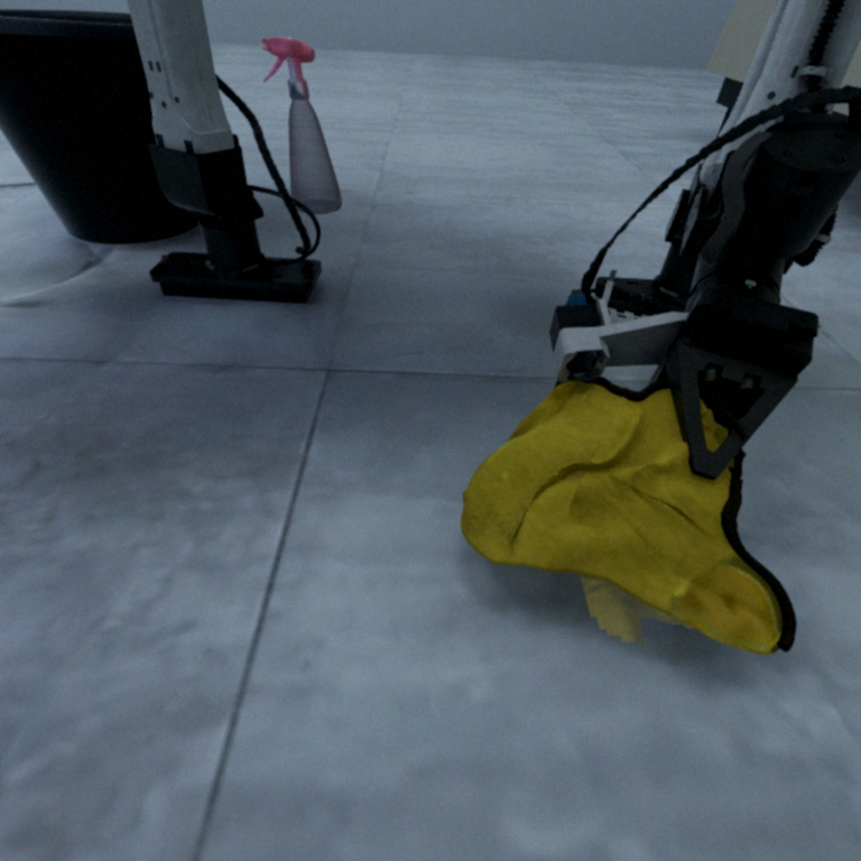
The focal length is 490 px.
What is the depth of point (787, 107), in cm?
28.6
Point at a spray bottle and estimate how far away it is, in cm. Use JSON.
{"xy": [309, 166], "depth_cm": 80.0}
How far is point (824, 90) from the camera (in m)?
0.280
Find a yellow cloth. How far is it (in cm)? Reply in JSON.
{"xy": [563, 474], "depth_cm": 29.6}
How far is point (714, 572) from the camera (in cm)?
26.9
